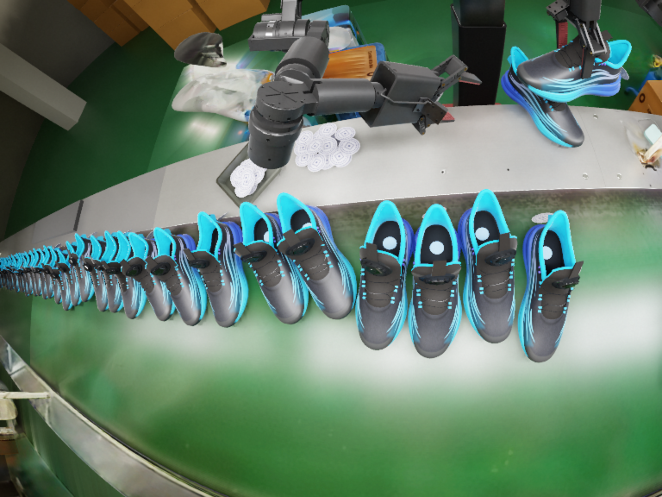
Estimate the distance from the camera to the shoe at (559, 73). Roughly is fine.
36 centimeters
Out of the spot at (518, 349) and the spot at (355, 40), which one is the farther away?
the spot at (355, 40)
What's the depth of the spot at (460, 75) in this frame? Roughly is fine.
38 centimeters
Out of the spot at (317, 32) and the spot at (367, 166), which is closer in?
the spot at (317, 32)
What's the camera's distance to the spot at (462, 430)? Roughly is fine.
47 centimeters
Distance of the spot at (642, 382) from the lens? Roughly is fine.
35 centimeters
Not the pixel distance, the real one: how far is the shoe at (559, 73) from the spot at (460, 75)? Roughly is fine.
21 centimeters
